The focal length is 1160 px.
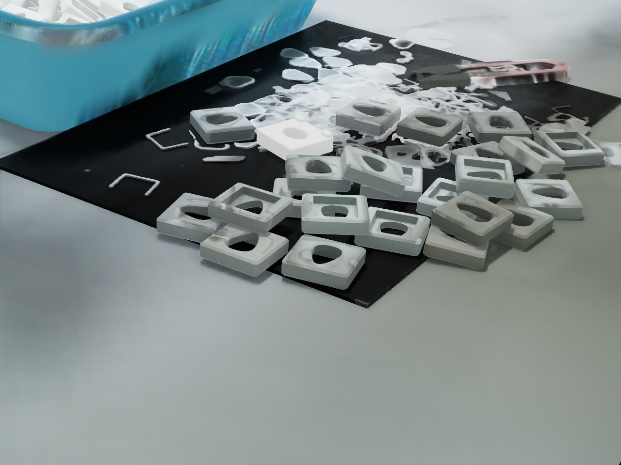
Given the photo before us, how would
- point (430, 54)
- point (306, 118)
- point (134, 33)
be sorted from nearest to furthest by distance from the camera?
point (134, 33)
point (306, 118)
point (430, 54)

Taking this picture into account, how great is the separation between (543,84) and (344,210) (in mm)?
240

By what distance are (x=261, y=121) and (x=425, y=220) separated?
14.1cm

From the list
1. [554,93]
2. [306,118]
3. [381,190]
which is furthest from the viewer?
[554,93]

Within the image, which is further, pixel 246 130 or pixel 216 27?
pixel 216 27

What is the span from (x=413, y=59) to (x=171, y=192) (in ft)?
0.788

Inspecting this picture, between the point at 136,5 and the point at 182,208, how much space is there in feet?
0.685

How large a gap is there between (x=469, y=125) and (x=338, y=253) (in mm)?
165

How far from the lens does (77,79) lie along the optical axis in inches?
23.11

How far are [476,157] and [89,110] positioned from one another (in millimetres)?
204

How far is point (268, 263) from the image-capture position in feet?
1.626

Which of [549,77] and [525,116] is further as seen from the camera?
[549,77]

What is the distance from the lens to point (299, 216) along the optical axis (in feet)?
1.768

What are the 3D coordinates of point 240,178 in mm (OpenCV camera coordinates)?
(-34, -26, 572)

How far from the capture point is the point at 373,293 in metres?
0.486

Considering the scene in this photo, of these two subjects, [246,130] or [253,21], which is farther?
[253,21]

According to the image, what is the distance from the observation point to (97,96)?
611mm

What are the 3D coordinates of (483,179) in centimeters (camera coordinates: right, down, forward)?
(8.3, -2.5, 55.4)

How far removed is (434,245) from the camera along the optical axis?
512mm

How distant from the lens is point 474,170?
0.572 m

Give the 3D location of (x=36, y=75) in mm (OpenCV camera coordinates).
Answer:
(-137, -79, 583)

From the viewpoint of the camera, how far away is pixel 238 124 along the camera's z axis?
611mm

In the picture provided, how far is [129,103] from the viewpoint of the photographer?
0.645 metres
